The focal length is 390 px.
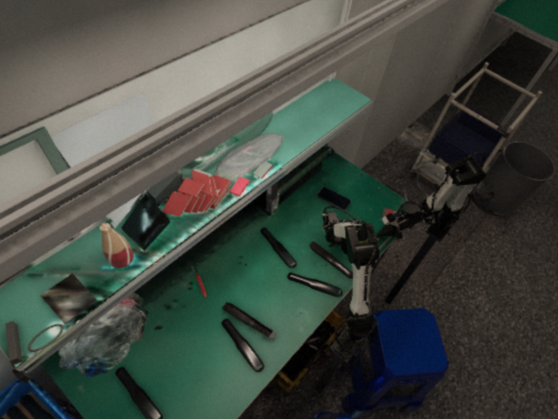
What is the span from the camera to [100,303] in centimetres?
106.3

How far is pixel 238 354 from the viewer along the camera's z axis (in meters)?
1.387

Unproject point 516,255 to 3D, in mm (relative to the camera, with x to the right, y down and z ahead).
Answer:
(1795, 351, 2787)

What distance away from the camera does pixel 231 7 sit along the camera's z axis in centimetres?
112.3

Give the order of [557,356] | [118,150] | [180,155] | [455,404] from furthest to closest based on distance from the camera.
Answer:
[557,356] > [455,404] > [180,155] > [118,150]

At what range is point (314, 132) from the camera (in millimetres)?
1526

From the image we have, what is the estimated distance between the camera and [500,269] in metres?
2.706

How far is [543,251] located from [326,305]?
2.269 m

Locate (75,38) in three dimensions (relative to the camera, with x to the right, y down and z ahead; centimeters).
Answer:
(-42.5, -35.9, 86.3)

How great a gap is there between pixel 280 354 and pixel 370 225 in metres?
0.572

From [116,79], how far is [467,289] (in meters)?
2.501

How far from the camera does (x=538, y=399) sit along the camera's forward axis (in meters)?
2.190

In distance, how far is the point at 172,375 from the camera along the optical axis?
1335 millimetres

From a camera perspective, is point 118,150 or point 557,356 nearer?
point 118,150

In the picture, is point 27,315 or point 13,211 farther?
point 27,315

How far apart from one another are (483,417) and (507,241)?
1.339m

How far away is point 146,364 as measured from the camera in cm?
135.5
